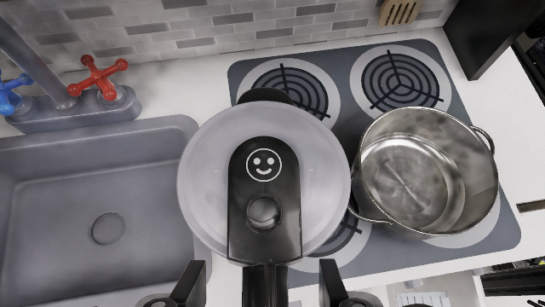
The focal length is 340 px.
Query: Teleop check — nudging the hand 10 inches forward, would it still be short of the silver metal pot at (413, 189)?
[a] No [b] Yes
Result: a
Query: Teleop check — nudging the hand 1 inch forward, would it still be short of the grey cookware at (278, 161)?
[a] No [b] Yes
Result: b
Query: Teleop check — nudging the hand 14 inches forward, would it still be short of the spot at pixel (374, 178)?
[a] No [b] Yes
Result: a
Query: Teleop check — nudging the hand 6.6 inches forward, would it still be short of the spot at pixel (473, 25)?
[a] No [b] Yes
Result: b
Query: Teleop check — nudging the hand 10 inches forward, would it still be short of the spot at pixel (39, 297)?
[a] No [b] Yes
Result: a
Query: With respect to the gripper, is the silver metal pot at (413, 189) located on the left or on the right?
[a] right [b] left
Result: a
